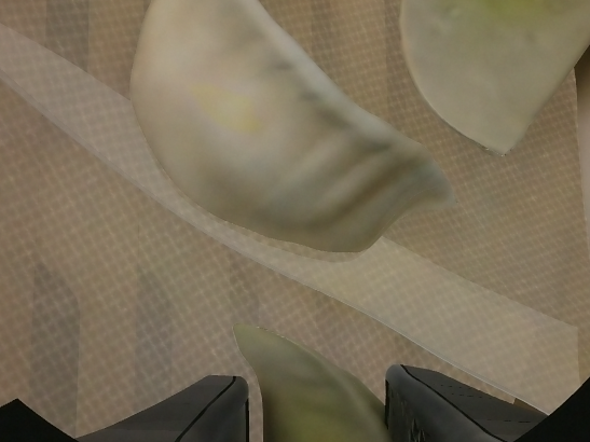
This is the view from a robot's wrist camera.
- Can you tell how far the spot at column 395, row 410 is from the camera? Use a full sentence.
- The camera sees the spot at column 395, row 410 at a depth of 9.2 centimeters.
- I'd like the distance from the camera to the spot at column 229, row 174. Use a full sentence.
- Relative to the camera, the spot at column 229, row 174 sits at a depth of 9.5 centimeters.
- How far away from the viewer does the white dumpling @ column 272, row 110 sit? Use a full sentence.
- By my estimate, the white dumpling @ column 272, row 110 is 9.0 centimeters from the camera.
